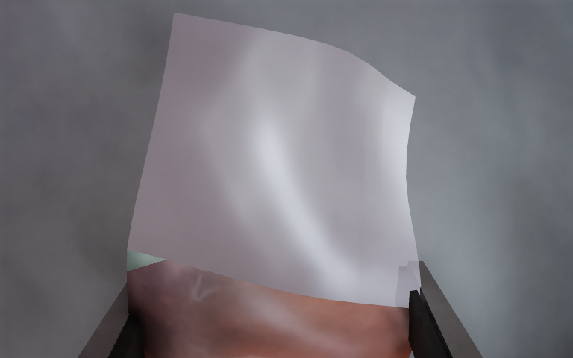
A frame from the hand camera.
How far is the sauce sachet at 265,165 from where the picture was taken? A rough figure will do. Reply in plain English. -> Measured from the camera, the sauce sachet at 265,165 is 9 cm away.
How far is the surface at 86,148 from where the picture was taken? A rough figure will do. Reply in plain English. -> Measured from the camera, the surface at 86,148 is 15 cm away.
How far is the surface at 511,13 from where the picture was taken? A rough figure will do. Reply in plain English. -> Measured from the camera, the surface at 511,13 is 15 cm away.
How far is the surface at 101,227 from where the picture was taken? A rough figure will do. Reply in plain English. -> Measured from the camera, the surface at 101,227 is 15 cm away.
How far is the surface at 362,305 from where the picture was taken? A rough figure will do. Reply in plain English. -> Measured from the camera, the surface at 362,305 is 10 cm away.
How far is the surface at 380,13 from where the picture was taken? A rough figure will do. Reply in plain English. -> Measured from the camera, the surface at 380,13 is 15 cm away.
